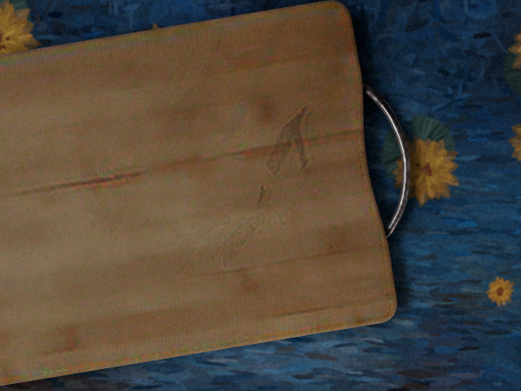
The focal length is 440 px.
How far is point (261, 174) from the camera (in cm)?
31.6
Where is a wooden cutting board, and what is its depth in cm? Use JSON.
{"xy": [192, 185], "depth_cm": 31.6}
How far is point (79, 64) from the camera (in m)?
0.31
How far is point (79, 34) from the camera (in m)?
0.33
